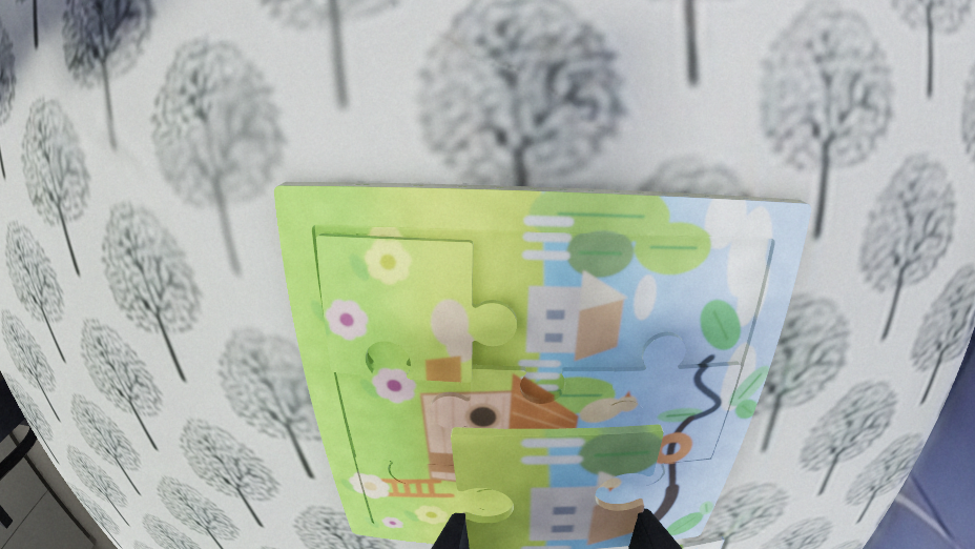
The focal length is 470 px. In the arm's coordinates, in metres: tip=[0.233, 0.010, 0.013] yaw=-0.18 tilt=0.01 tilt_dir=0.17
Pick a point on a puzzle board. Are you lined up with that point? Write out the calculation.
Puzzle board: pixel (644, 259)
Spot straight below the gripper: (543, 421)
Error right in the picture ≈ 0.026 m
Error up in the picture ≈ 0.053 m
Picture right, in the arm's axes = (cos(yaw), sin(yaw)) = (cos(-0.18), sin(-0.18)) = (0.984, -0.179)
Picture up, in the arm's axes = (-sin(yaw), cos(yaw)) = (0.179, 0.984)
Move = error right · picture right + error up · picture up = 0.026 · (0.984, -0.179) + 0.053 · (0.179, 0.984) = (0.035, 0.047) m
Goal = tip + move = (0.233, 0.010) + (0.035, 0.047) = (0.268, 0.057) m
Length of the move = √(0.035² + 0.047²) = 0.059 m
Lined up (within 0.02 m)? 0.059 ≥ 0.02, so no
